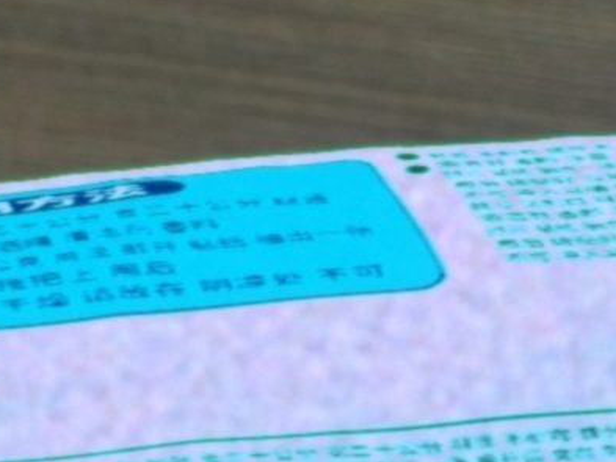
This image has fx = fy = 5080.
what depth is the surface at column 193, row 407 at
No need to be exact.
~45 centimeters.
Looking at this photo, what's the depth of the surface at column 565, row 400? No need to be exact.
~45 centimeters.
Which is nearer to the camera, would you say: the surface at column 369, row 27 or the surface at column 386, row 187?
The surface at column 386, row 187.
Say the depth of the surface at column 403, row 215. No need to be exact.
~49 centimeters.
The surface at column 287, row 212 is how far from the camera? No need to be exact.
~49 centimeters.
